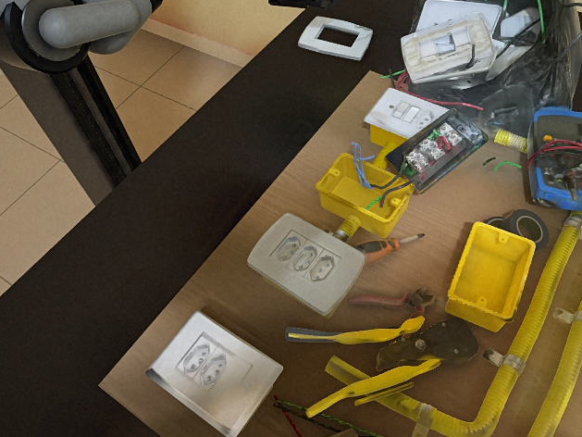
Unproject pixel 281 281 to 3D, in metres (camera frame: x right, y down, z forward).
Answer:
(-0.010, 0.070, 0.581)

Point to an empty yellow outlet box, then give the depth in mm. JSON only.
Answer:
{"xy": [496, 252], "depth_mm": 626}

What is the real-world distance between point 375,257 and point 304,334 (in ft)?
0.445

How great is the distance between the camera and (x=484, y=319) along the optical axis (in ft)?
1.857

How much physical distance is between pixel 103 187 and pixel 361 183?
674mm

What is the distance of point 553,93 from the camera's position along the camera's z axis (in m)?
0.681

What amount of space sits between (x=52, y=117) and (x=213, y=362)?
650 mm

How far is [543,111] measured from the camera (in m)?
0.688

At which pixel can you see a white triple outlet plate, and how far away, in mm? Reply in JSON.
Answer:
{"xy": [315, 255], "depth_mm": 602}

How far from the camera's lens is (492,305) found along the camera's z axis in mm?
594

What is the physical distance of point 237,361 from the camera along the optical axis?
0.534 meters

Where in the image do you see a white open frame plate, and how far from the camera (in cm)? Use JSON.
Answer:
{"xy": [364, 33], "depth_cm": 90.1}

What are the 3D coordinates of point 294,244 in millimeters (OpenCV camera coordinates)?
(4, 31, 613)

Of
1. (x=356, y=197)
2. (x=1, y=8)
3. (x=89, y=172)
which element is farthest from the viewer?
(x=89, y=172)

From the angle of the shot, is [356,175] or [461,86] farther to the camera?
[461,86]

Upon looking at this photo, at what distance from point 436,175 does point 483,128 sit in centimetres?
14.6

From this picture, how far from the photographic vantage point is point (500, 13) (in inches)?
30.10

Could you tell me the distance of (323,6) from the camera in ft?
2.621

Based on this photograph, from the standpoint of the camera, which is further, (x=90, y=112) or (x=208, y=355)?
(x=90, y=112)

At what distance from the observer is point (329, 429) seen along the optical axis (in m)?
0.537

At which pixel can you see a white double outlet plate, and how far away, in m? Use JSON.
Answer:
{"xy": [216, 375], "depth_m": 0.543}
